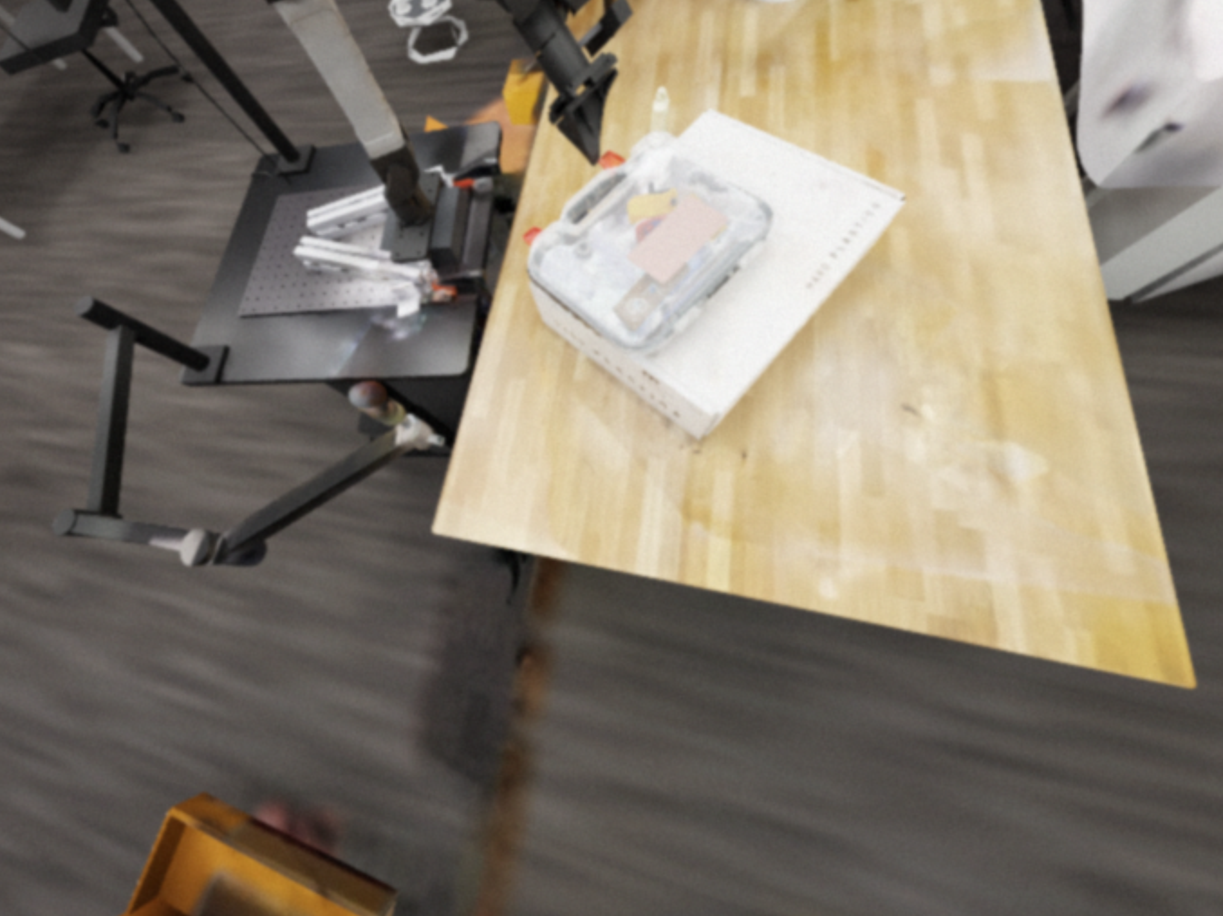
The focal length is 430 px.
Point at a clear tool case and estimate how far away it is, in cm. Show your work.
Location: (674, 250)
Endpoints: (572, 314), (720, 163)
Span in the image = √((720 - 572)² + (314 - 163)²) = 211 px
Physical span ≈ 27.5 cm
Depth = focal length · physical span / span in the image = 430 · 27.5 / 211 = 56.0 cm
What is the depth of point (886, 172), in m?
0.74
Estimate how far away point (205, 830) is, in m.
1.04
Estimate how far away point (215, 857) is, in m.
1.07
